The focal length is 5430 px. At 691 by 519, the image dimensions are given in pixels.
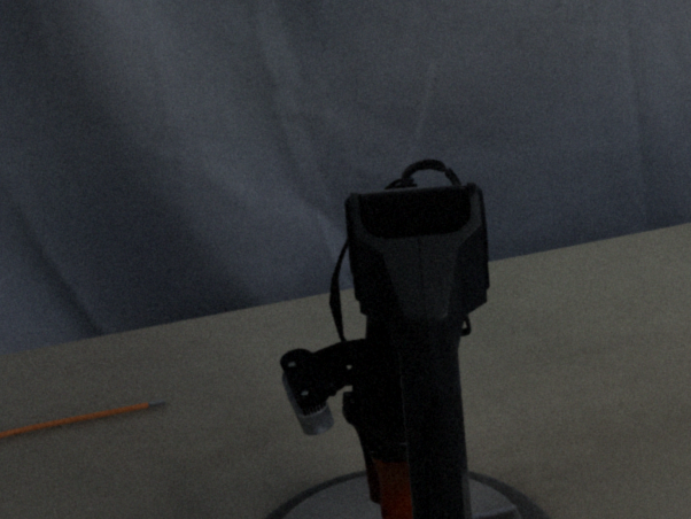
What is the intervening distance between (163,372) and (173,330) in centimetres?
6.7

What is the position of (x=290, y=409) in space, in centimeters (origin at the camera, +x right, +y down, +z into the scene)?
(-4.4, 12.1, 439.8)

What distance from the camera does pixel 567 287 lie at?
4.52 m

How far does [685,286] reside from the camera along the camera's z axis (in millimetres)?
4508

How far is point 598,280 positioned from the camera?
4528 mm

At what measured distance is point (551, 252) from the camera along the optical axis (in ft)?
15.01

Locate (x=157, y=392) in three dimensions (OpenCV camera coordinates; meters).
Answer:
(-0.153, 0.108, 4.439)

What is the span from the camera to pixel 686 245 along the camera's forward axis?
14.979ft

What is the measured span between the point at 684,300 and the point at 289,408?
1.145 feet

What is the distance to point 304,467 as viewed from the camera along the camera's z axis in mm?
4320

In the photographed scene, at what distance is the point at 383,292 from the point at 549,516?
0.51 meters

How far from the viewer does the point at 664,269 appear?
453.5 centimetres

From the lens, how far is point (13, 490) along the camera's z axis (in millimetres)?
4330

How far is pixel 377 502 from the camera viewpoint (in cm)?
418.3

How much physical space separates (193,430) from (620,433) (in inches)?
13.68

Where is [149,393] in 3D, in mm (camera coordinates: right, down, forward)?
(-160, 109, 4439)
